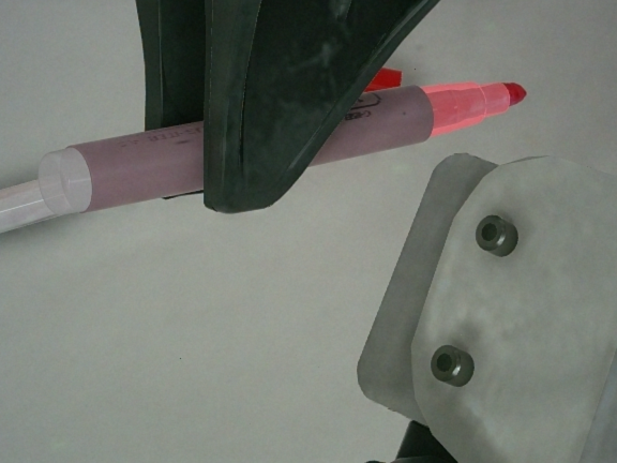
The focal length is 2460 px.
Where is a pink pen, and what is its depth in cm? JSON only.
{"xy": [77, 167], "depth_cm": 42.0}
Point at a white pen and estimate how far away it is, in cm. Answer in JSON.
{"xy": [23, 197], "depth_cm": 55.8}
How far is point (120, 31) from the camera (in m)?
0.599
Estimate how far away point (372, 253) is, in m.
0.569
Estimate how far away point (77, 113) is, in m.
0.584
